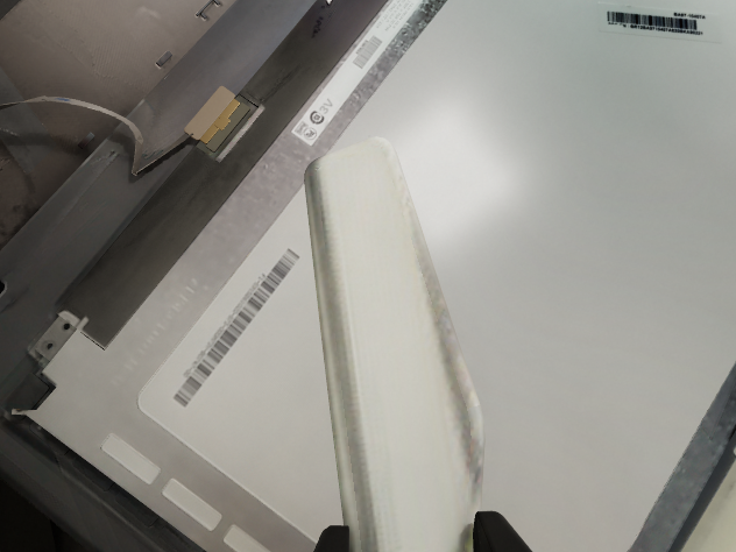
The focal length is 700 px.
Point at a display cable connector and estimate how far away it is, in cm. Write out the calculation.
Pixel: (209, 120)
Endpoints: (194, 139), (234, 93)
Size in the image = sqrt((234 - 194)^2 + (139 - 93)^2) = 61 px
True size: about 2.3 cm
Distance = focal length * true size / size in the image = 700 * 2.3 / 61 = 26.4 cm
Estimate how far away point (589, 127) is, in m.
0.266
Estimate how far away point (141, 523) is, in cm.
22.9
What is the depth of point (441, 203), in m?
0.255
